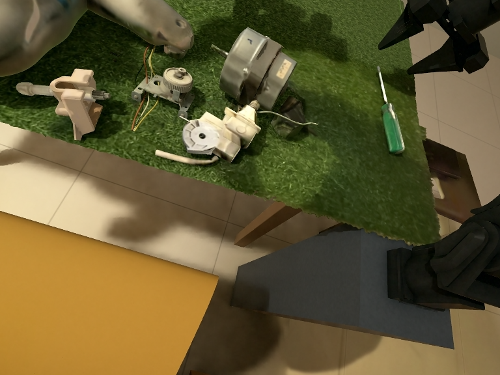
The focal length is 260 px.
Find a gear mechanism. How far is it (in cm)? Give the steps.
Pixel: (175, 89)
Edge pixels: (144, 78), (194, 98)
Apparent span = √((194 − 144)² + (98 − 78)²) = 54 px
Real span ≈ 6.8 cm
Distance = focal length × real span ÷ apparent span = 260 × 6.8 ÷ 54 = 32.7 cm
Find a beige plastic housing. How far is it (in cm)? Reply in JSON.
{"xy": [81, 109], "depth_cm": 26.5}
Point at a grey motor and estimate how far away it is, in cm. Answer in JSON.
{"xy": [252, 72], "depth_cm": 30.9}
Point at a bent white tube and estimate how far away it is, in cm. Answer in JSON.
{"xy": [187, 161], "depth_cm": 31.2}
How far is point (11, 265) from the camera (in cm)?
27.3
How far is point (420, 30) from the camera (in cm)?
36.7
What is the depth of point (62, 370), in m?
0.272
